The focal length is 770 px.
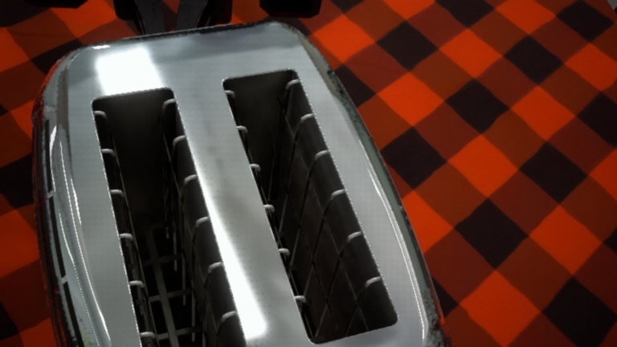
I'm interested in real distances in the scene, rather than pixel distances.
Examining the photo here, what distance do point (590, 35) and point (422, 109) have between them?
193 mm

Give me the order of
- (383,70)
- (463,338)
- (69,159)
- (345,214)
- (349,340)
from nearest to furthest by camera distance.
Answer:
(349,340) < (69,159) < (345,214) < (463,338) < (383,70)

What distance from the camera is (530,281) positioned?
0.529 meters

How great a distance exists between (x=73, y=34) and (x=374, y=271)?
401 mm

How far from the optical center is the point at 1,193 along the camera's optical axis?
52.0 cm

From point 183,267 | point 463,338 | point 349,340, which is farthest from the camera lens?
point 463,338

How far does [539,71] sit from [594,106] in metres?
0.054

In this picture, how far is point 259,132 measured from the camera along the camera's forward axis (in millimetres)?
398

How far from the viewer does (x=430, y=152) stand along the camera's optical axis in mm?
587

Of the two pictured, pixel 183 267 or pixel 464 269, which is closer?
pixel 183 267

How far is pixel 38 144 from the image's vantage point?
0.335 m

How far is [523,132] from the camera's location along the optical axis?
0.609m

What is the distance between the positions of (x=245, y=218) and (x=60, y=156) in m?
0.082

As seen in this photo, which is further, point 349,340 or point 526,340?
point 526,340

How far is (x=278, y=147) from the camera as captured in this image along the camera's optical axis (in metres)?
0.414

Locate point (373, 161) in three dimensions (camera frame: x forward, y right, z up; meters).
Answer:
(0.336, 0.029, 0.005)

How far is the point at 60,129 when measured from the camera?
32.5 centimetres

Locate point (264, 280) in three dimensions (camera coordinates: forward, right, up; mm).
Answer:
(294, -17, -41)

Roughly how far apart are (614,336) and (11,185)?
0.419 meters

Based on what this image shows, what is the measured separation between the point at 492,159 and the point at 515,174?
0.067 ft

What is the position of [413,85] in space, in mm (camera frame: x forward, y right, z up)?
(626, 85, 72)

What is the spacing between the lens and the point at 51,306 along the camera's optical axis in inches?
11.73

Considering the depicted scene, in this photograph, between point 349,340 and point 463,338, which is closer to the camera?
point 349,340
